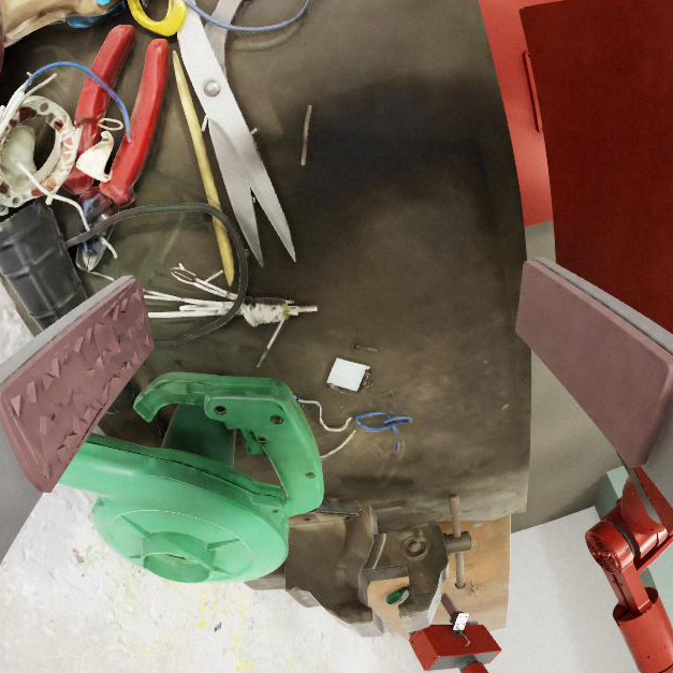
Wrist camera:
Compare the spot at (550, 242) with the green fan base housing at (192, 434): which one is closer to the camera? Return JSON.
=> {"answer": "green fan base housing at (192, 434)"}
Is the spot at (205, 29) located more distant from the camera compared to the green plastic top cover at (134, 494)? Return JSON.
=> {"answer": false}
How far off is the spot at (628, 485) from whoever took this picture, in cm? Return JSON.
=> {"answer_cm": 34.1}
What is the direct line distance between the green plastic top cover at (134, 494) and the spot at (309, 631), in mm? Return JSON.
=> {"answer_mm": 675}
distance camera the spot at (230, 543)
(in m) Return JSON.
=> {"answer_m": 0.286}
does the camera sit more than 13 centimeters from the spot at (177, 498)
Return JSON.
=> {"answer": true}
